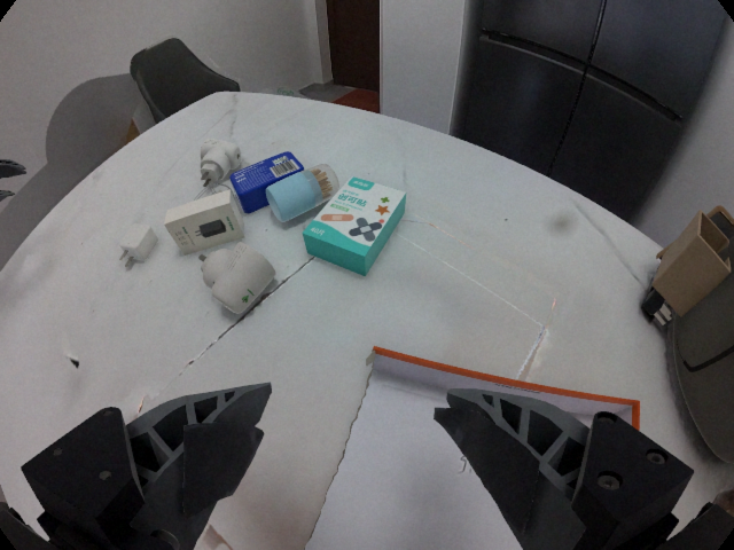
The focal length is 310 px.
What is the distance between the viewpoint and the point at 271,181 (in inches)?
13.07

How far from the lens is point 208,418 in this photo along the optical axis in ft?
0.224

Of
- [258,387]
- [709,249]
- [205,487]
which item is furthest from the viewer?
[709,249]

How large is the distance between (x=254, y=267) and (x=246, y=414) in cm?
17.3

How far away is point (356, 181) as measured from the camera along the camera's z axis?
327mm

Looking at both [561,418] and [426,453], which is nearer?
[561,418]

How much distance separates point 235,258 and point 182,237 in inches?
4.07

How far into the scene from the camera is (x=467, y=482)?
180 mm

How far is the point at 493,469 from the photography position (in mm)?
65

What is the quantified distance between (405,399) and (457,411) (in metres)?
0.137

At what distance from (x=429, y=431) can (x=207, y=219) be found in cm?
28.6

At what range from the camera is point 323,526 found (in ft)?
0.538

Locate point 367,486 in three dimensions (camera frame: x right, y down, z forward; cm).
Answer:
(0.0, 15.0, 18.2)

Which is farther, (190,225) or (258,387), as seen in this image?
(190,225)

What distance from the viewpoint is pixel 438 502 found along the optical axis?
0.567ft

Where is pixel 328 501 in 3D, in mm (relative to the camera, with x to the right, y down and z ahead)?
(-27, 160, 176)

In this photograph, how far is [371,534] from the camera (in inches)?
6.31
